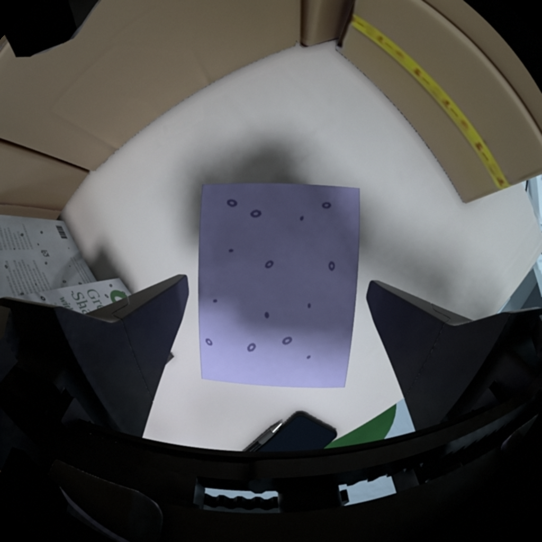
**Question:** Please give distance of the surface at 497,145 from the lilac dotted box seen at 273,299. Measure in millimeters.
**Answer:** 267 millimeters

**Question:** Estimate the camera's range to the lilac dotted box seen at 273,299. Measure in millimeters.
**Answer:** 125 millimeters

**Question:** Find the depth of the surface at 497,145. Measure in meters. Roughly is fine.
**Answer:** 0.15 meters

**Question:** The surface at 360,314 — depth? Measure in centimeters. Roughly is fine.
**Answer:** 27 centimeters

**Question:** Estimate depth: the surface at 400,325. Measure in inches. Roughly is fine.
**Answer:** 3 inches

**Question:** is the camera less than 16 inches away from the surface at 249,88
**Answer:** yes

